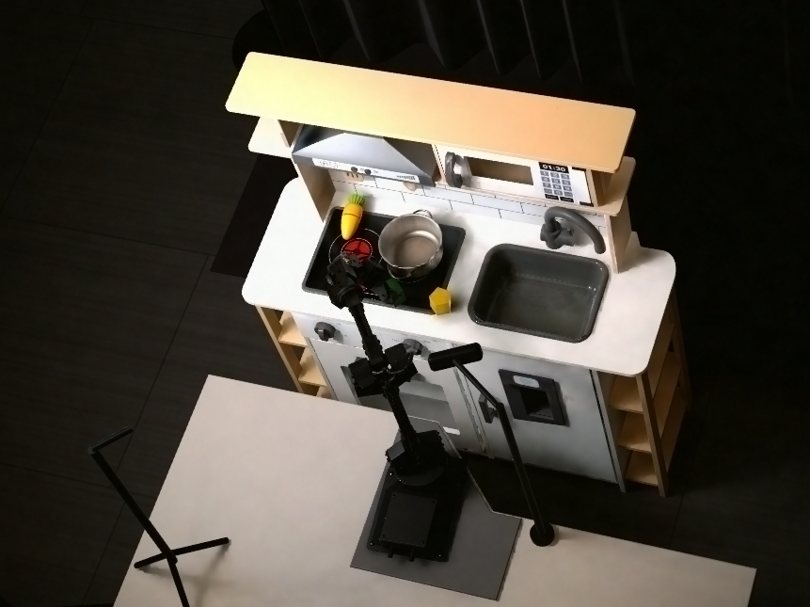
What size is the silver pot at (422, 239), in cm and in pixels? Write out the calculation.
Real size: about 11.9 cm
Edge pixels: (383, 259), (441, 231)
Size in the image = sqrt((441 - 383)^2 + (259 - 231)^2) = 64 px
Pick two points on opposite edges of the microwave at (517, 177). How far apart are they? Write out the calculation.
Real size: about 25.6 cm
Edge pixels: (442, 165), (588, 189)
Size in the image = sqrt((588 - 442)^2 + (189 - 165)^2) = 148 px
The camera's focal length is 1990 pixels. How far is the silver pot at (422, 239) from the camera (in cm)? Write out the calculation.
Distance from the camera = focal length * real size / size in the image = 1990 * 11.9 / 64 = 370.0 cm
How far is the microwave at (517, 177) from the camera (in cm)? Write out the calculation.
Distance from the camera = focal length * real size / size in the image = 1990 * 25.6 / 148 = 344.2 cm
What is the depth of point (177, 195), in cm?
466.1
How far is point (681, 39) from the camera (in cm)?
446.2
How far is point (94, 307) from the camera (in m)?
4.532
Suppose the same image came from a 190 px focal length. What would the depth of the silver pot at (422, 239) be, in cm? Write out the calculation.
Distance from the camera = focal length * real size / size in the image = 190 * 11.9 / 64 = 35.3 cm
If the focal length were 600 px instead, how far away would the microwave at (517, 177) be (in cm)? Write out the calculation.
Distance from the camera = focal length * real size / size in the image = 600 * 25.6 / 148 = 103.8 cm
